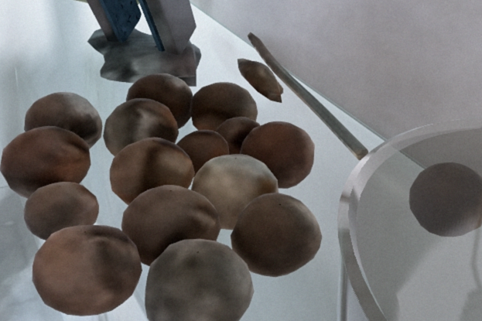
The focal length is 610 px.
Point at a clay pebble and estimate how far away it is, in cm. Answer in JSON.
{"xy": [210, 295], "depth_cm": 12.1}
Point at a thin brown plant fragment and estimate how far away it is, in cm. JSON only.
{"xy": [258, 75], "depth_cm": 24.9}
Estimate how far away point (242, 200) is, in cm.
15.7
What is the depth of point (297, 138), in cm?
18.1
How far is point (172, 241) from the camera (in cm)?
13.9
